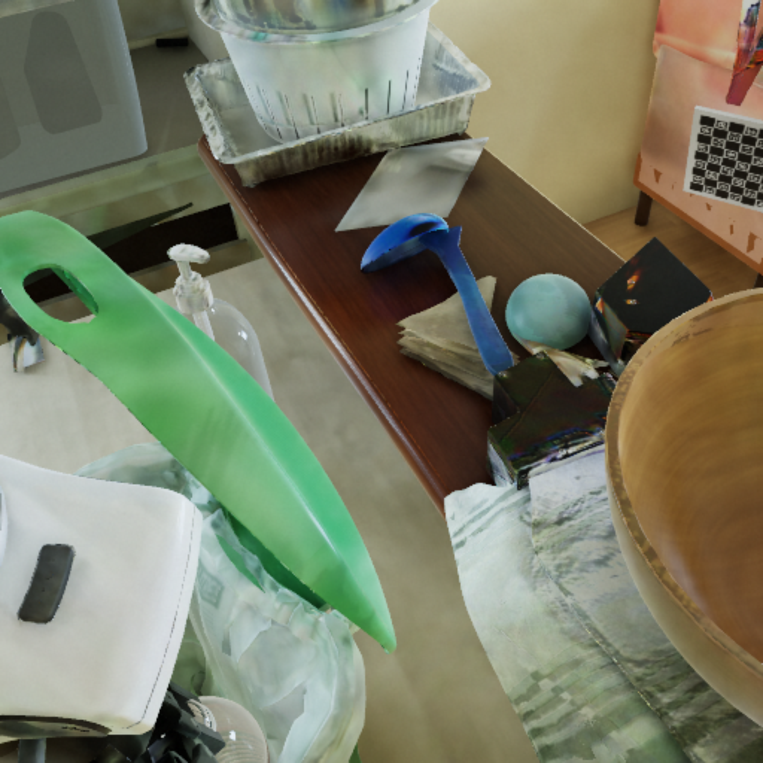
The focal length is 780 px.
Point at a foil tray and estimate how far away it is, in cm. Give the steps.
Location: (239, 136)
Endpoints: (216, 159), (470, 112)
Span in the image = √((470 − 216)² + (159 − 112)²) = 258 px
True span ≈ 28.4 cm
Distance = focal length × true span / span in the image = 780 × 28.4 / 258 = 85.9 cm
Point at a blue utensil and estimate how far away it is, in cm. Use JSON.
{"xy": [441, 239], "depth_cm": 71.2}
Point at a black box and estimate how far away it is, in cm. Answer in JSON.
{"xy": [537, 441], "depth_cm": 51.7}
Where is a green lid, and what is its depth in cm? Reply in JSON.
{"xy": [303, 523], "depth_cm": 24.0}
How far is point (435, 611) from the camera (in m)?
0.66
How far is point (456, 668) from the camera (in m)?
0.62
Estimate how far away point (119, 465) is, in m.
0.49
